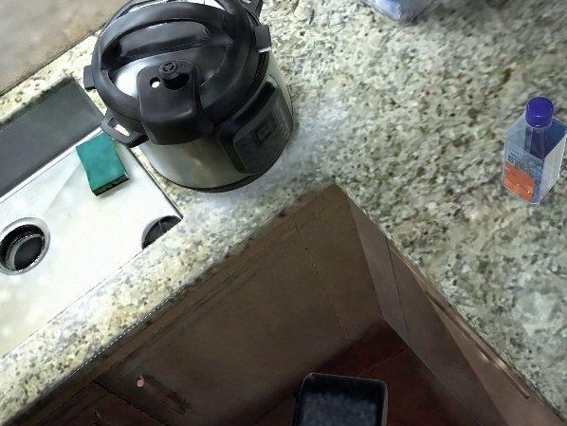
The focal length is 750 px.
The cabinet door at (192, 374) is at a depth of 136 centimeters.
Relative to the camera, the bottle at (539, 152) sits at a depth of 90 centimeters.
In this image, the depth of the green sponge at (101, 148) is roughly 140 centimeters.
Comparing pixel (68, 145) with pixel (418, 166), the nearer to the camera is pixel (418, 166).
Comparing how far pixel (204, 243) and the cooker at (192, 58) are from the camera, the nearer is the cooker at (192, 58).
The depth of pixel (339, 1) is 127 centimeters.
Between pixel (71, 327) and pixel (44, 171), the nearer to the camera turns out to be pixel (71, 327).
